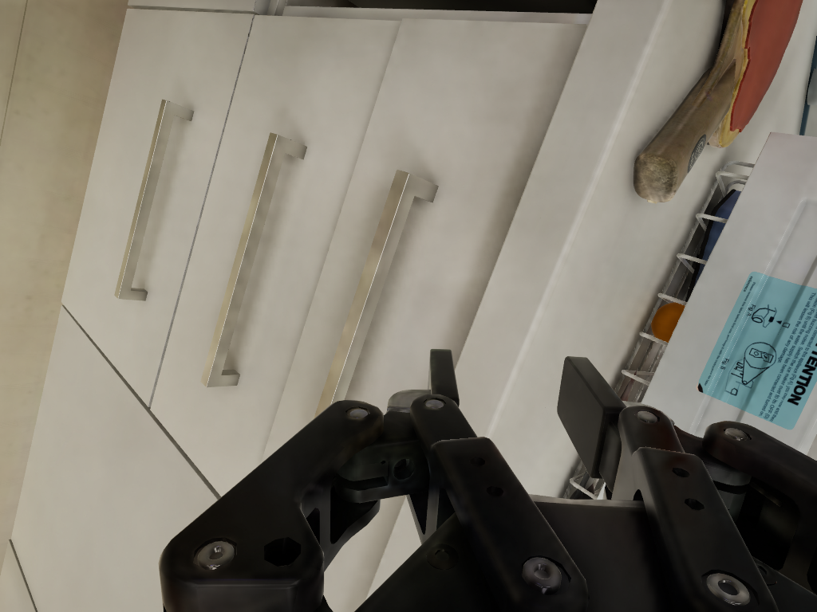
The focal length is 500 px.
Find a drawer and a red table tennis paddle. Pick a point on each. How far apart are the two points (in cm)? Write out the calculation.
Drawer: pixel (163, 115), depth ≈ 55.7 cm
Red table tennis paddle: pixel (681, 143), depth ≈ 27.2 cm
Gap in the image plane ≈ 43.8 cm
Depth gap = 55.7 - 27.2 = 28.5 cm
Total distance = sqrt(gap in the image plane^2 + depth gap^2) = sqrt(43.8^2 + 28.5^2) = 52.3 cm
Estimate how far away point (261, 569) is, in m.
0.073
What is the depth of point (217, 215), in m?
0.532
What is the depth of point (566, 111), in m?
0.269
